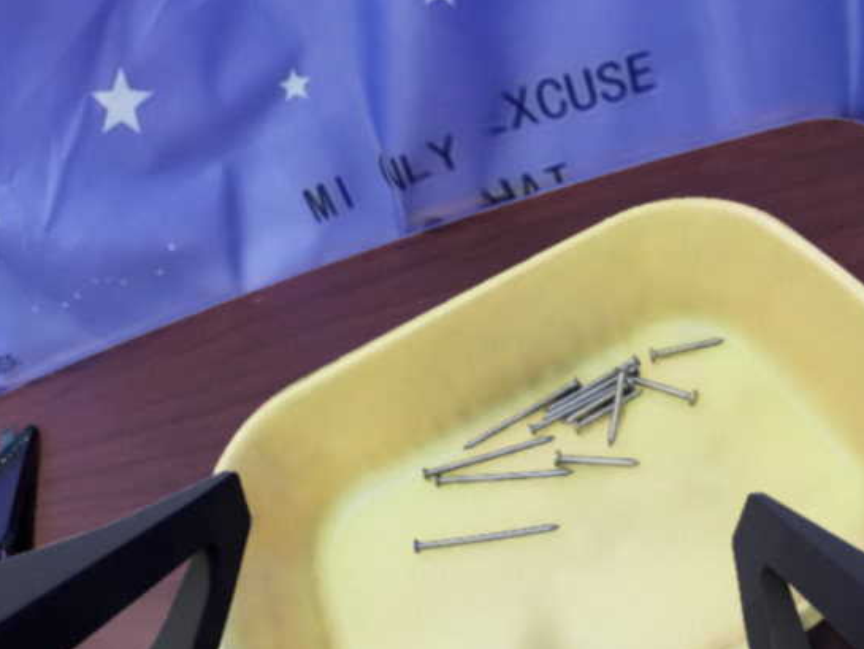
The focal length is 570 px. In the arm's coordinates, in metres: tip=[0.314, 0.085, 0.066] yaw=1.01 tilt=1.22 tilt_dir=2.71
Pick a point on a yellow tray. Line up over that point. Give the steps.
Yellow tray: at (642, 611)
Where the gripper would land: (594, 636)
Gap right in the image ≈ 0.018 m
Gap up in the image ≈ 0.008 m
Image right, in the arm's axes = (cos(yaw), sin(yaw)) = (cos(1.01), sin(1.01)) = (0.532, 0.847)
Image up, in the arm's axes = (-sin(yaw), cos(yaw)) = (-0.847, 0.532)
Move = gap right * image right + gap up * image up = 0.018 * (0.532, 0.847) + 0.008 * (-0.847, 0.532) = (0.003, 0.020) m
New position = tip + move = (0.314, 0.085) + (0.003, 0.020) = (0.317, 0.105) m
Distance to move = sqrt(0.003^2 + 0.020^2) = 0.02022 m
Lined up before the move (within 0.02 m)? 0.02022 >= 0.02, so no
